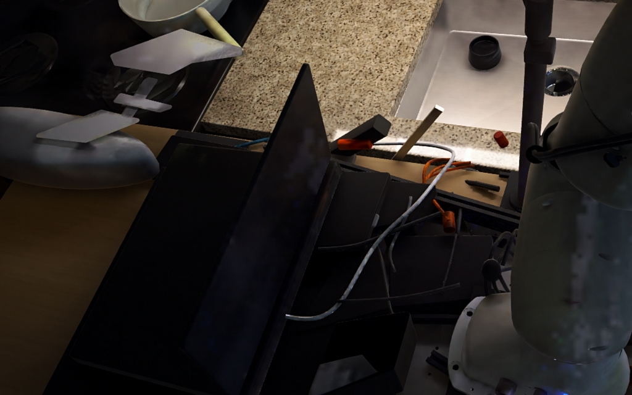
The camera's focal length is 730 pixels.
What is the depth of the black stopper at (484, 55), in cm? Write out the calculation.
Physical size ≈ 7.8 cm
Opposite edges: (484, 35), (484, 70)
Size in pixels = 70 - 35 = 35 px
Depth = focal length * physical size / size in pixels = 730 * 7.8 / 35 = 162.7 cm
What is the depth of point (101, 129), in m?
1.327
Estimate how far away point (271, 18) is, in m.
1.657
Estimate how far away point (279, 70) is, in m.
1.555
